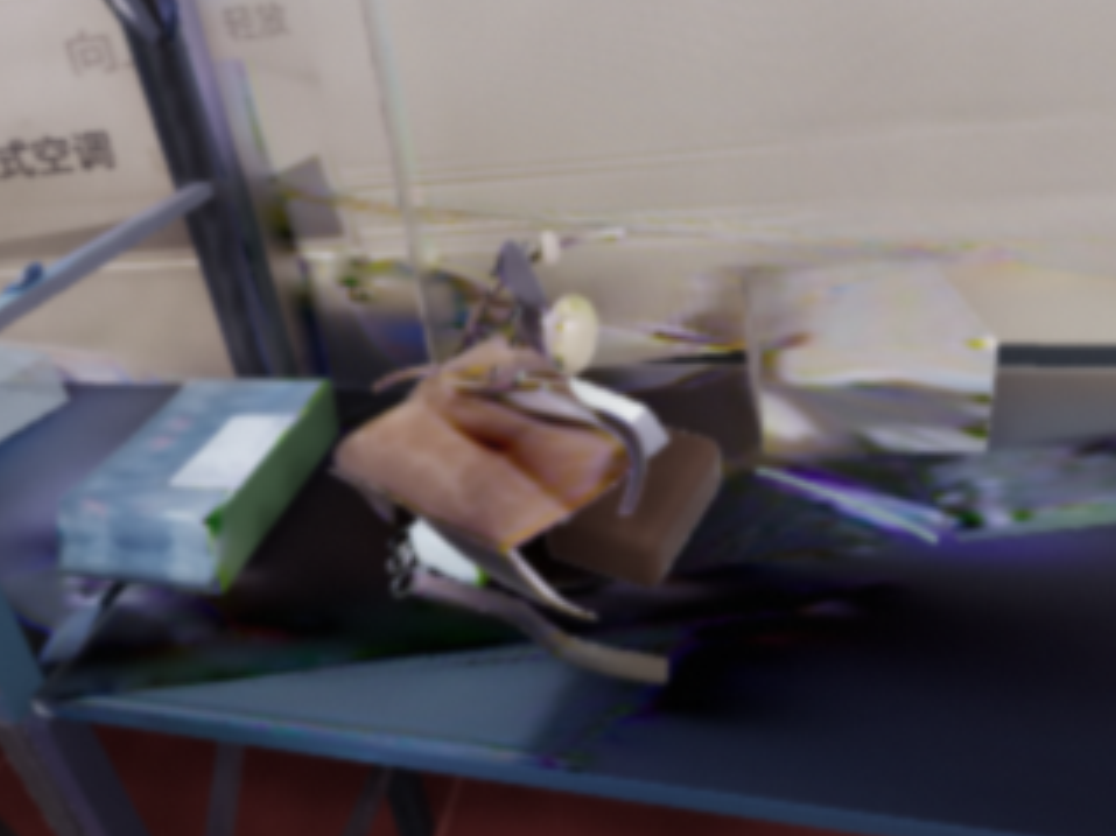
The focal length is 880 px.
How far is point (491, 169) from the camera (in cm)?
79.8
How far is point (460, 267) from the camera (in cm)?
84.0
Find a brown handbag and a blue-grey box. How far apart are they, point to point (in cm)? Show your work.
Brown handbag: at (540, 466), depth ≈ 58.3 cm
Blue-grey box: at (194, 522), depth ≈ 64.8 cm
Difference across the image ≈ 26.0 cm
Depth difference = 64.8 - 58.3 = 6.5 cm
Distance = √(difference across the image² + depth difference²) = √(26.0² + 6.5²) = 26.8 cm
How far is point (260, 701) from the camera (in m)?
0.57
